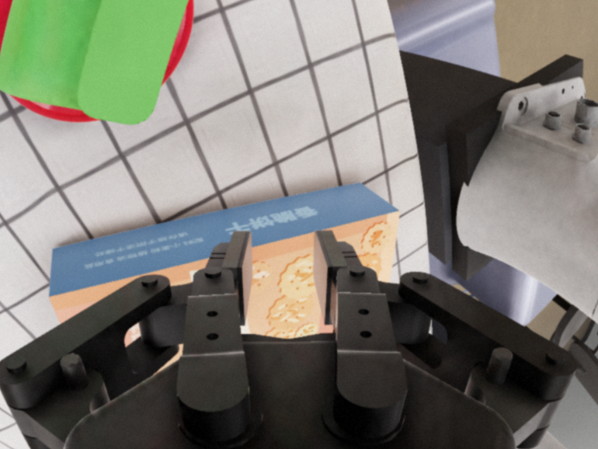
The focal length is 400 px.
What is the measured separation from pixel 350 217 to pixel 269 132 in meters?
0.068

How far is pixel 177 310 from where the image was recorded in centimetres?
10.9

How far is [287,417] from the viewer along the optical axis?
65 millimetres

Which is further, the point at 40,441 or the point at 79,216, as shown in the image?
the point at 79,216

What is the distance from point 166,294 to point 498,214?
268 millimetres

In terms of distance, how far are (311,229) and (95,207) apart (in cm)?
11.9

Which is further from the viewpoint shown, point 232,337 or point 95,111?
point 95,111

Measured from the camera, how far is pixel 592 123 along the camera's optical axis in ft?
0.897

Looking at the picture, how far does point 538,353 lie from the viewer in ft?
0.254

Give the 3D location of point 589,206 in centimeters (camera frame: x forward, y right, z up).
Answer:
(23.2, 20.7, 1.1)

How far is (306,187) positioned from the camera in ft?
0.837

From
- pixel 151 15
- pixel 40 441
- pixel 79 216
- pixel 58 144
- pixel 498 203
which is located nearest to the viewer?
pixel 40 441

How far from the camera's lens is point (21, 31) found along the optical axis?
103 mm

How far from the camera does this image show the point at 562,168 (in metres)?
0.247

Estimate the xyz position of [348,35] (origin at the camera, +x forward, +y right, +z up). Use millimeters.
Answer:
(215, 30, 111)

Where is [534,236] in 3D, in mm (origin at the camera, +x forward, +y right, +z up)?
(266, 178, -10)

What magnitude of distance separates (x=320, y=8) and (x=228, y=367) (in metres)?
0.199

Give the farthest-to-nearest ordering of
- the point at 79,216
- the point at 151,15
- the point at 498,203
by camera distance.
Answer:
the point at 498,203
the point at 79,216
the point at 151,15

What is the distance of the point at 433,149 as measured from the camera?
30.6 centimetres

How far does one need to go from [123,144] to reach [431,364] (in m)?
0.171

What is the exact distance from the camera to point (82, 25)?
11.0cm

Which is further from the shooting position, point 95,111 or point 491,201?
point 491,201

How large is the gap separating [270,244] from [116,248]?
8.2 centimetres
